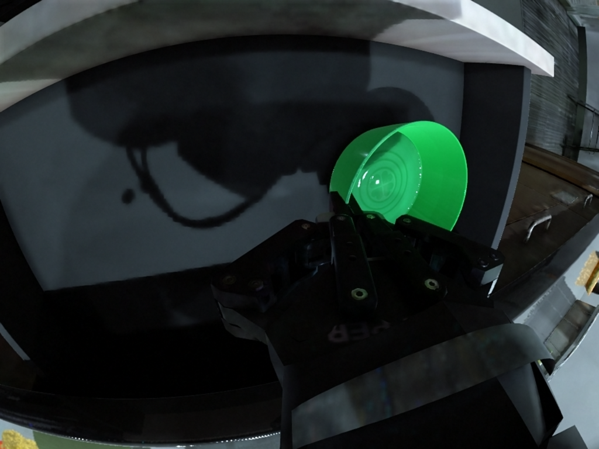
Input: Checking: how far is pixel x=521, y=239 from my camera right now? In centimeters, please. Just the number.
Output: 31.7
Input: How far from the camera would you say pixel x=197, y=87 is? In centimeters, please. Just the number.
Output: 14.2
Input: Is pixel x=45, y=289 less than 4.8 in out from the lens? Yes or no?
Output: No.
